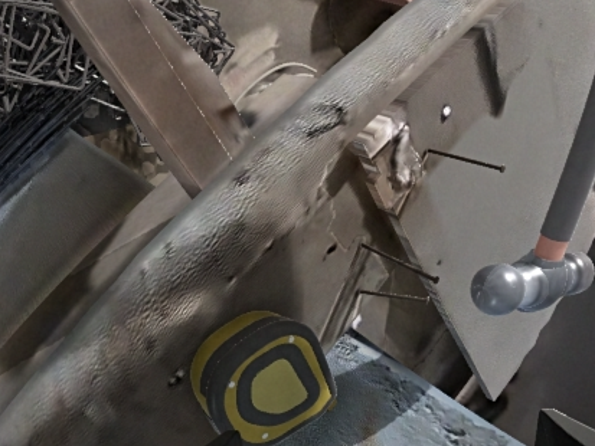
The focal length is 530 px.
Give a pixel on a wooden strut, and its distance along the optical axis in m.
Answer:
(131, 78), 0.280 m

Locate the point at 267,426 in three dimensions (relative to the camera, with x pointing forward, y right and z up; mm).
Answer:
(264, -18, -106)

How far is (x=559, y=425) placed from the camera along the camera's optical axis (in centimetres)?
8.7

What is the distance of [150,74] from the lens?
0.286 m

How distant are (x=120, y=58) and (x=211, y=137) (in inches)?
3.03

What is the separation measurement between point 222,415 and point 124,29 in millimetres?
206

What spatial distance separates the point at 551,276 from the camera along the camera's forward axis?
10.35 inches

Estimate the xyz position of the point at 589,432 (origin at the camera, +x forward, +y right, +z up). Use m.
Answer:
(0.080, 0.051, -0.039)

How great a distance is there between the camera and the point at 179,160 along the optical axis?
1.032 ft

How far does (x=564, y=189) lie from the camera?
0.828ft

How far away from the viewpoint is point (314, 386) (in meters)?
0.278

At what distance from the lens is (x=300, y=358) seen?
10.44 inches

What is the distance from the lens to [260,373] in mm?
251
